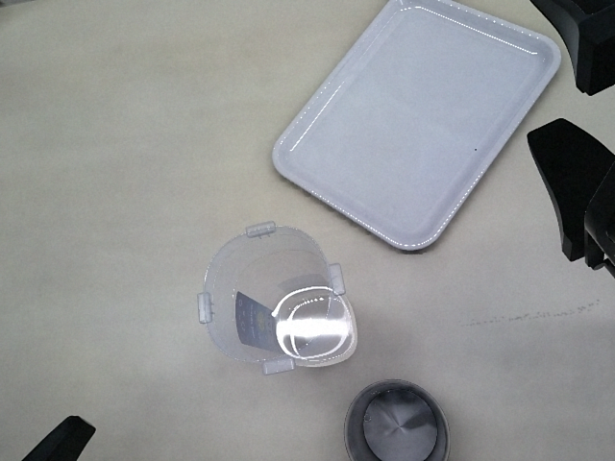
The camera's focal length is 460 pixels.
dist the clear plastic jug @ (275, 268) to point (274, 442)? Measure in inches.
approx 6.4 inches

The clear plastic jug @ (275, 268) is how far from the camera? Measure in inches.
About 13.5 inches from the camera.

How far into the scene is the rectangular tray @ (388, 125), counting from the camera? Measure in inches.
I'd estimate 18.4 inches.

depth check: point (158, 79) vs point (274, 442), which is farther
Point (158, 79) is the farther one.

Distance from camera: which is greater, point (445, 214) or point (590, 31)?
Point (445, 214) lies farther out.

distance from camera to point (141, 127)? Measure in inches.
Roughly 21.4 inches from the viewpoint.

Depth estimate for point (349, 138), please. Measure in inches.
About 18.6 inches from the camera.

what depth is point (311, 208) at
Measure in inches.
Looks like 18.1 inches.

